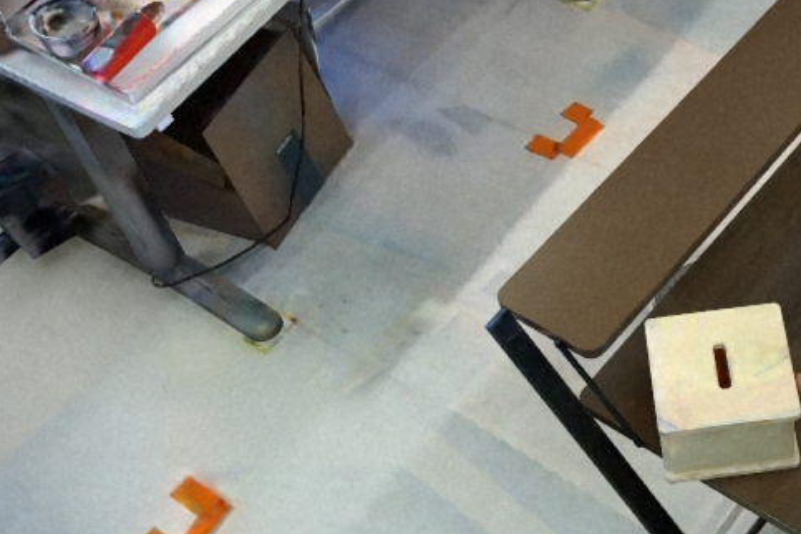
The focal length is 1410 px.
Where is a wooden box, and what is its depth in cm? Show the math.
Location: (722, 427)
Edges: (718, 310), (740, 474)
Apparent span = √((740 − 718)² + (474 − 310)²) = 165 px
True span ≈ 18.1 cm
Depth = focal length × true span / apparent span = 1410 × 18.1 / 165 = 154.7 cm
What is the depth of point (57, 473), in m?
2.527
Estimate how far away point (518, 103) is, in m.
2.978
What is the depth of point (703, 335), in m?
1.539
